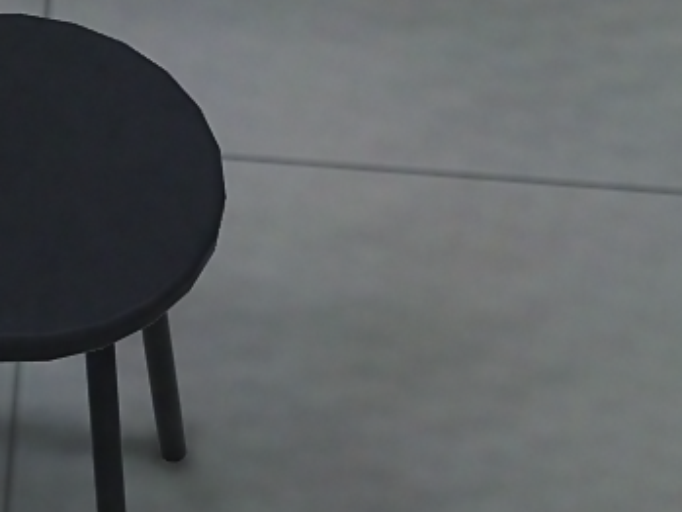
Between the stool near (47, 126) and point (92, 26), the nearer to the camera turns out to be the stool near (47, 126).
Of point (190, 2) and point (22, 129), the more remote from the camera is point (190, 2).
The distance of the stool near (47, 126) from point (83, 384) is about 0.49 m.
The distance from the camera to point (624, 333) is 4.93 m.
distance from point (22, 129) to point (190, 2) is roughly 0.74 m
Straight-line distance, point (262, 425) to point (92, 26): 0.44 m.
The z-distance from the camera to point (585, 34) is 5.14 m.
Along the camera's viewing axis, point (83, 384) is 4.84 m out.
